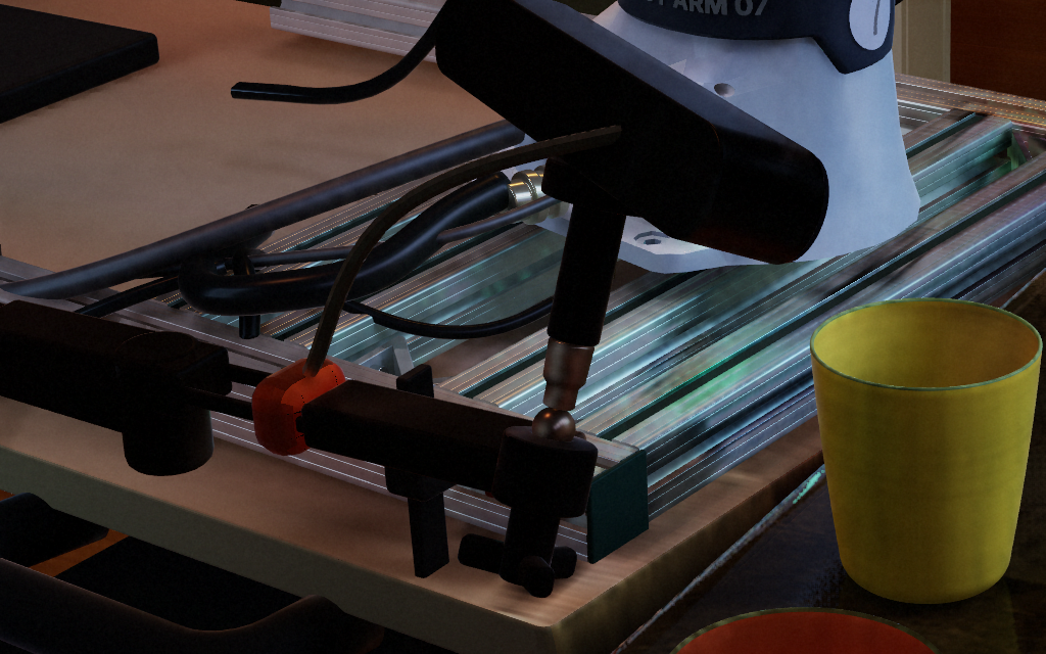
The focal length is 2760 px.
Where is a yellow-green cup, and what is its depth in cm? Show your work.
Pixel: (952, 403)
Edge pixels: (896, 600), (931, 297)
Span in the image = sqrt((931 - 896)^2 + (600 - 297)^2) = 305 px
True span: about 10.5 cm
Distance = focal length * true span / span in the image = 2760 * 10.5 / 305 = 95.0 cm
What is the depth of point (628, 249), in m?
1.288
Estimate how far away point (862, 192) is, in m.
1.283
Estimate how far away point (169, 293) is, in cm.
132.9
